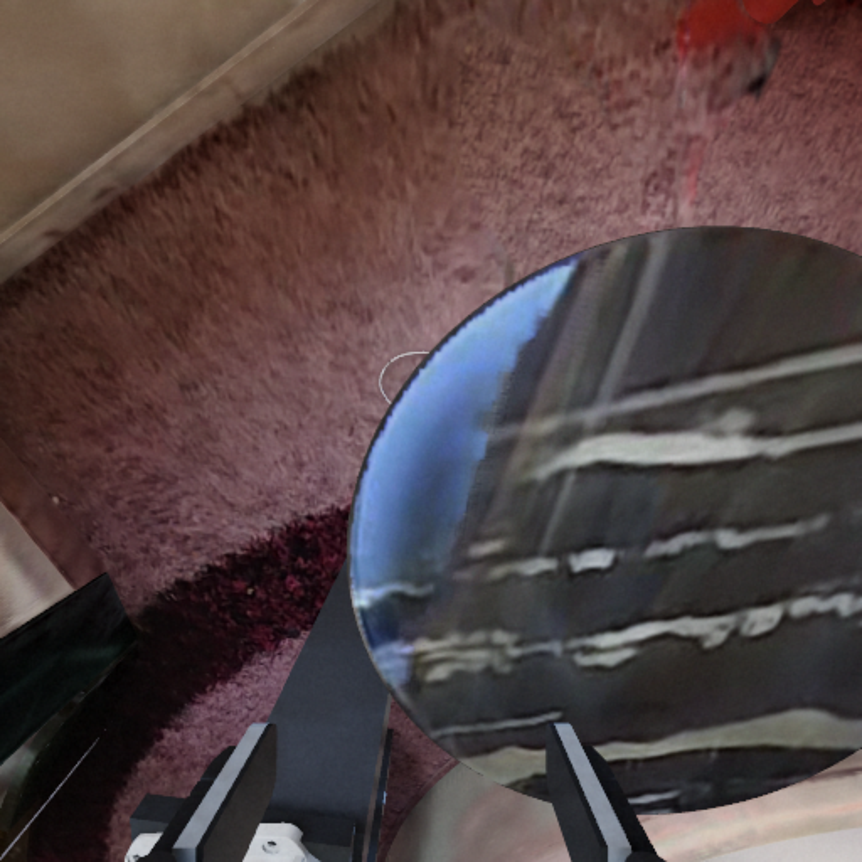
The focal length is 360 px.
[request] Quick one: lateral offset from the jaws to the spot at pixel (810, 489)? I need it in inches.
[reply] 11.2 in to the right.
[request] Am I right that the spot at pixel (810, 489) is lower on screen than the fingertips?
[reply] No.
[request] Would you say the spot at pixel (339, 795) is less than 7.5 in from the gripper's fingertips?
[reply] No.
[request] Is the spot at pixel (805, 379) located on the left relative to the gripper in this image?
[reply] No.
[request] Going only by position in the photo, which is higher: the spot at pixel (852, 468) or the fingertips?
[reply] The spot at pixel (852, 468).
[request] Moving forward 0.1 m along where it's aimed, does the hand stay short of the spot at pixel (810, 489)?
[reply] Yes.
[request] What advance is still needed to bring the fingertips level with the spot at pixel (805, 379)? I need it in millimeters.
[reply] Approx. 125 mm.
